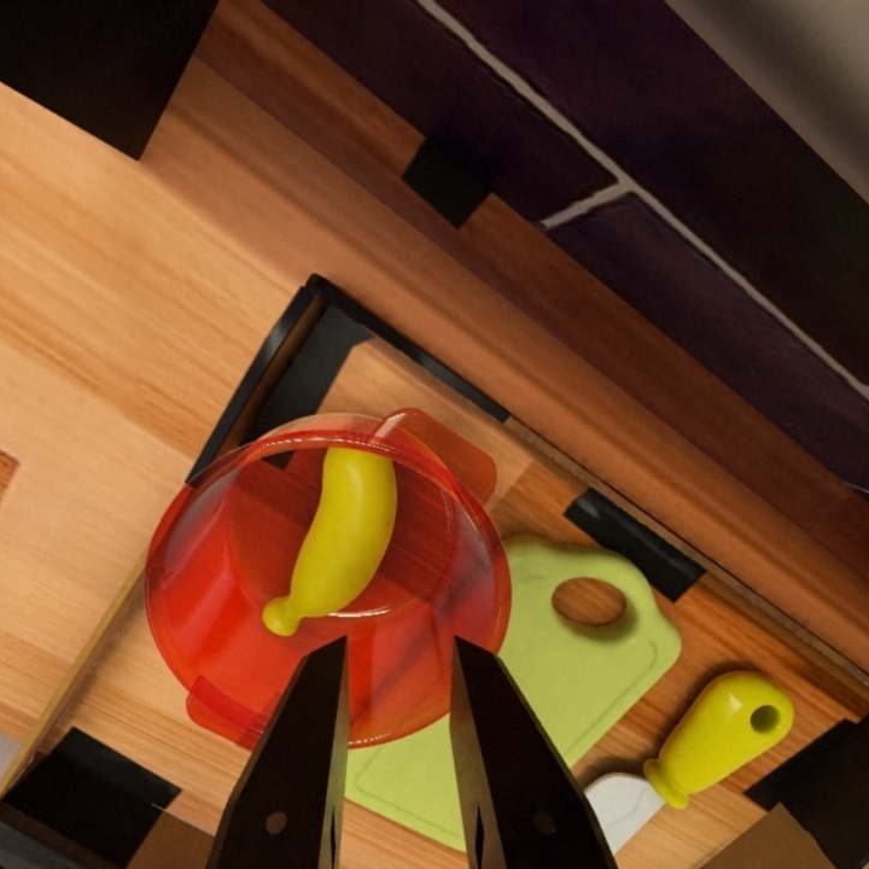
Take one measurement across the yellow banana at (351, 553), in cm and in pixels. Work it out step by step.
Actual size ≈ 2.3 cm
Edge pixels: (306, 535), (378, 564)
Apparent size = √((378 - 306)² + (564 - 535)²) = 78 px
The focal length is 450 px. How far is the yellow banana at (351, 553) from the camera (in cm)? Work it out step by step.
Distance from the camera = focal length · actual size / apparent size = 450 · 2.3 / 78 = 13.3 cm
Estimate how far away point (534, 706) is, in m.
0.163
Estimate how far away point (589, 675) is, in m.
0.159
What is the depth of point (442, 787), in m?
0.173
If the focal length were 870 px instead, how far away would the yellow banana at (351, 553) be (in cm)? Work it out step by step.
Distance from the camera = focal length · actual size / apparent size = 870 · 2.3 / 78 = 25.7 cm
